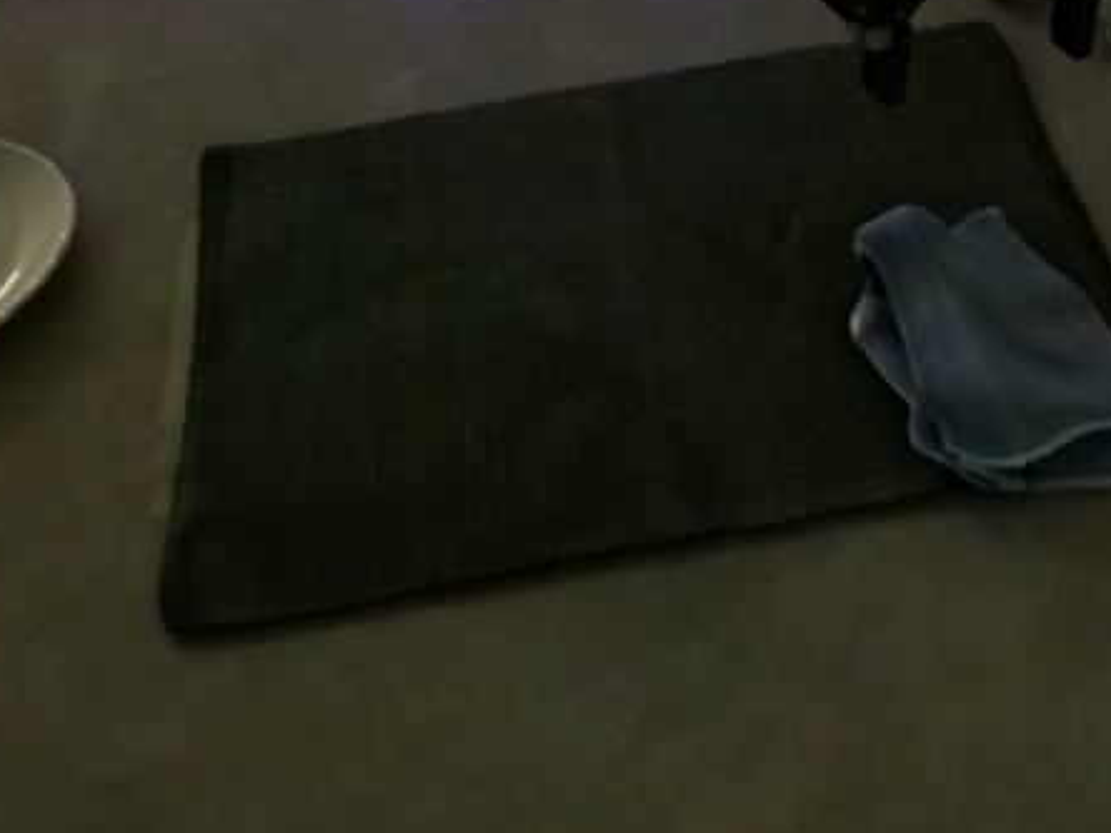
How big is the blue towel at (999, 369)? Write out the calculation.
Real size ≈ 15.5 cm
Opposite edges: (878, 217), (1093, 487)
Apparent size = √((1093 − 878)² + (487 − 217)²) = 345 px
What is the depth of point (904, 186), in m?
0.955
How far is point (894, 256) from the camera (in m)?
0.861
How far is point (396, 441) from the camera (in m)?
0.842
